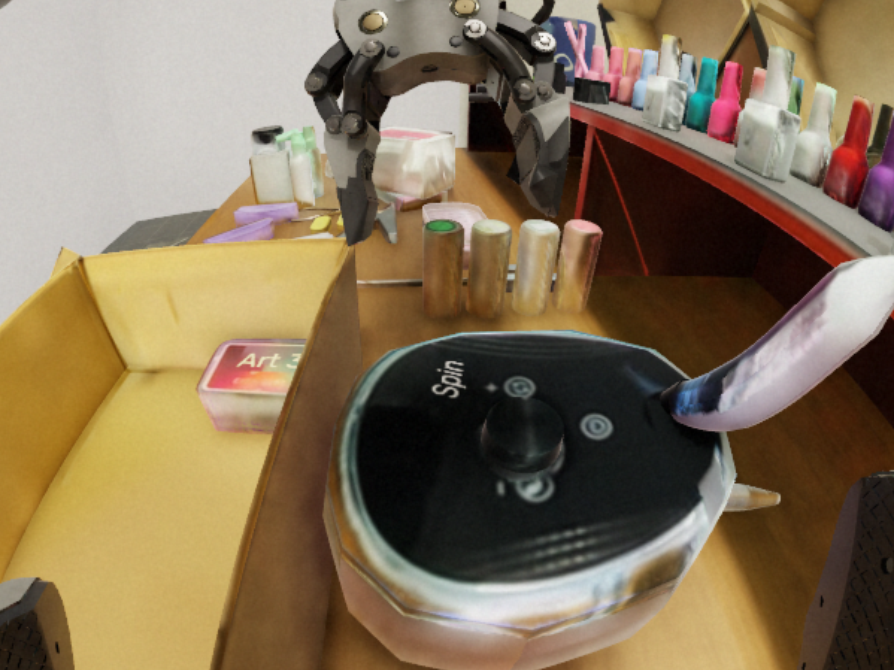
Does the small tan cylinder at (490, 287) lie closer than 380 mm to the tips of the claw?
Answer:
yes
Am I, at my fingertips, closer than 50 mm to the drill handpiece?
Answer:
no
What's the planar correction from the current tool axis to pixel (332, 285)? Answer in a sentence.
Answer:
Shift 48 mm left and 96 mm up.
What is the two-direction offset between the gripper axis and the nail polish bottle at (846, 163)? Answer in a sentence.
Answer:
I'd say 258 mm right and 176 mm up.
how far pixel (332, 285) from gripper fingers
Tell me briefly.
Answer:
approx 165 mm
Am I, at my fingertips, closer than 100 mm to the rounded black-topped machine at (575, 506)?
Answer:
yes
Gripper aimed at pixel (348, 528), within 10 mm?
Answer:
no
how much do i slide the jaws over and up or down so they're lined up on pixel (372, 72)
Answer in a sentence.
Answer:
Shift 26 mm left and 174 mm up.
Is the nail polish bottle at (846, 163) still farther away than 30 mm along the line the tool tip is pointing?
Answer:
yes
